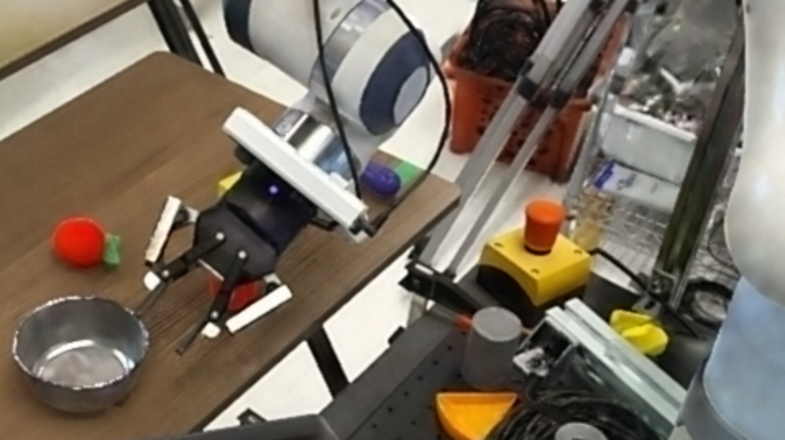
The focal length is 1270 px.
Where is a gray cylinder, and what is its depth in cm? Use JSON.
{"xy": [500, 343], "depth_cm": 109.7}
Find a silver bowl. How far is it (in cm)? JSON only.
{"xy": [81, 350], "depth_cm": 117.9}
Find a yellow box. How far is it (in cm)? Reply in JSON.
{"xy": [549, 275], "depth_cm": 119.2}
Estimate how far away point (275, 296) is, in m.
1.09
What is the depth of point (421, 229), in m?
1.33
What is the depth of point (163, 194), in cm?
136.6
